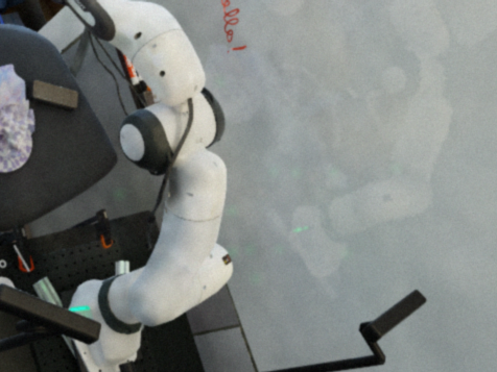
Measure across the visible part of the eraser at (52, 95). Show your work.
True size ≈ 12.9 cm
Opposite edges: (29, 89), (77, 102)
Size in the image = √((77 - 29)² + (102 - 89)²) = 50 px
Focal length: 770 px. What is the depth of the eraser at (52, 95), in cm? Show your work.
Distance from the camera = focal length · true size / size in the image = 770 · 12.9 / 50 = 198.7 cm
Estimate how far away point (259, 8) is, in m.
1.755
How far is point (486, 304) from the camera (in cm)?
150.9
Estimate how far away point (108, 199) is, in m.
2.359
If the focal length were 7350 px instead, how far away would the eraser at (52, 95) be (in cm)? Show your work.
Distance from the camera = focal length · true size / size in the image = 7350 · 12.9 / 50 = 1896.3 cm
